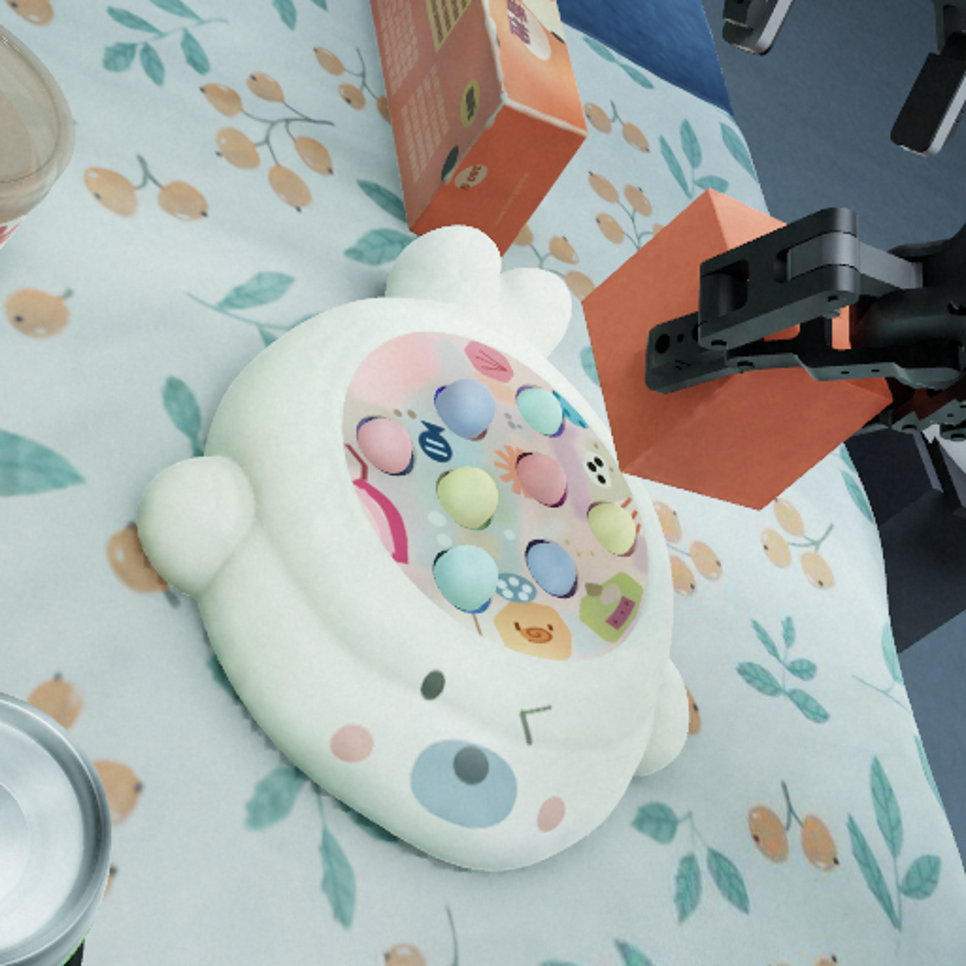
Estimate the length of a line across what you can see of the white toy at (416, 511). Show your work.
Actual size ≈ 20.1 cm
Opposite edges: (294, 328), (613, 807)
Size in pixels = √((613 - 294)² + (807 - 328)²) = 576 px
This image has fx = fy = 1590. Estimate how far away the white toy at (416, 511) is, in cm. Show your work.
Depth = focal length × actual size / size in pixels = 1590 × 20.1 / 576 = 55.5 cm
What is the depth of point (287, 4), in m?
0.767
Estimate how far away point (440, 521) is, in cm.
54.4
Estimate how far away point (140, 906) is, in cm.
43.7
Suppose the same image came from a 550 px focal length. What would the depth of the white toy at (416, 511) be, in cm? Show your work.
Depth = focal length × actual size / size in pixels = 550 × 20.1 / 576 = 19.2 cm
